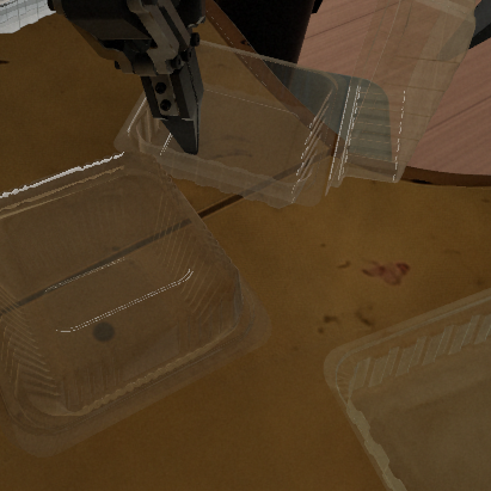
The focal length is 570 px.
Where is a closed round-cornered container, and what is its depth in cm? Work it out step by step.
Location: (126, 287)
Opposite edges: (34, 180), (152, 403)
Size in the image = sqrt((152 - 34)^2 + (403 - 180)^2) = 252 px
Physical size: about 9.4 cm
Depth = focal length * physical size / size in the image = 570 * 9.4 / 252 = 21.3 cm
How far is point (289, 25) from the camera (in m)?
0.733
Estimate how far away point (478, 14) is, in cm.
28.5
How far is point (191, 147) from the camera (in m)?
0.305
